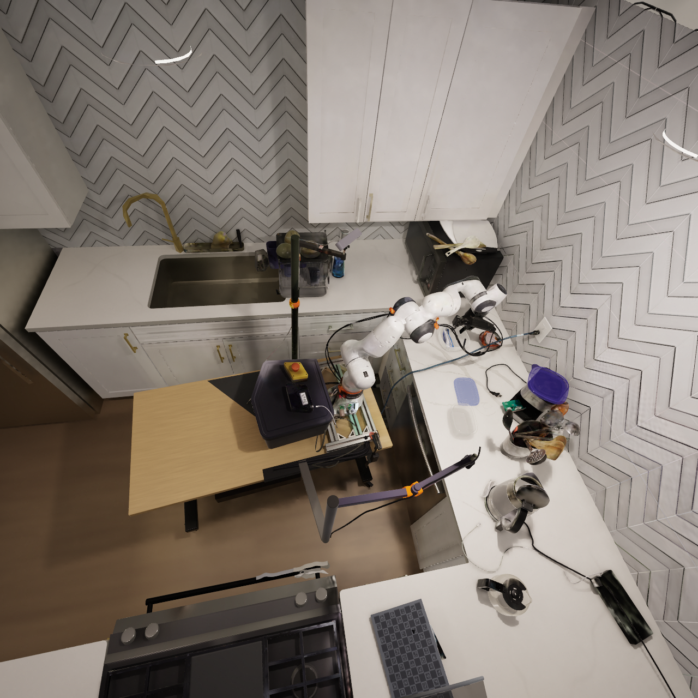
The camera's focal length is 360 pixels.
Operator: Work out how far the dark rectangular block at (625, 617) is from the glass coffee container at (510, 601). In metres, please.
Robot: Just about 0.46 m.
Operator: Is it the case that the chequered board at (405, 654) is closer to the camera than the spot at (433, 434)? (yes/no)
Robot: yes
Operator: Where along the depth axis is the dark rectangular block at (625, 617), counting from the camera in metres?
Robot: 1.29 m, roughly.
